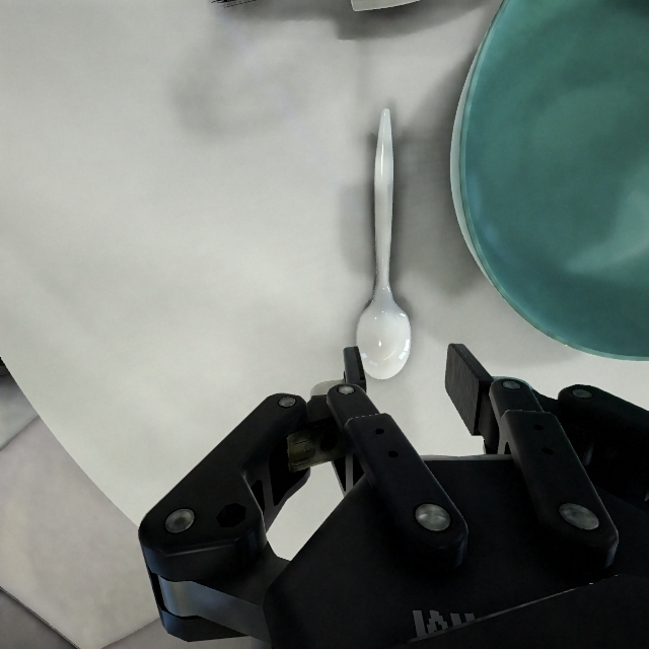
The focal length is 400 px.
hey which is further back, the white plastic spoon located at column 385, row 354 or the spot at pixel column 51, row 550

the spot at pixel column 51, row 550

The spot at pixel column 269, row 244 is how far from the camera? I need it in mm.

about 219 mm

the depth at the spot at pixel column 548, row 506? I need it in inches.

about 2.8 in

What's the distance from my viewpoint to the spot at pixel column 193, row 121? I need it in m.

about 0.200 m

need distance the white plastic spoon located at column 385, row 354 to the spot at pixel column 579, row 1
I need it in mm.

about 182 mm

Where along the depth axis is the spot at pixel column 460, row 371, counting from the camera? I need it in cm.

about 15.0 cm

